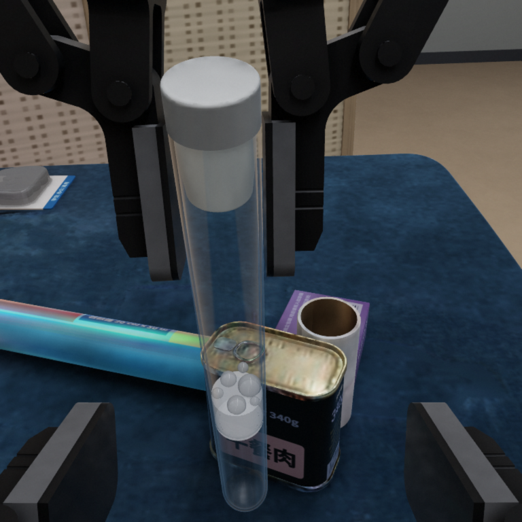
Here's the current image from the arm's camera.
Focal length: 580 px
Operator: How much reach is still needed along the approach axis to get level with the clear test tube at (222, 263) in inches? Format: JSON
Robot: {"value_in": 1.2}
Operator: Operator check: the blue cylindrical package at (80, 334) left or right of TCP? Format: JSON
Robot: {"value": "left"}
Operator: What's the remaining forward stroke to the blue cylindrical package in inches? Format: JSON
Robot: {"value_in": 14.1}
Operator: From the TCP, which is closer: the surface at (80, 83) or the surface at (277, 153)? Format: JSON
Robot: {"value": "surface at (277, 153)"}
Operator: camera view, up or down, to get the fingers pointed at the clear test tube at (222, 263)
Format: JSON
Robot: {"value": "up"}
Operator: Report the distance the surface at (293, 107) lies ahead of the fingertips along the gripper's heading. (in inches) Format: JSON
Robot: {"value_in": 0.6}
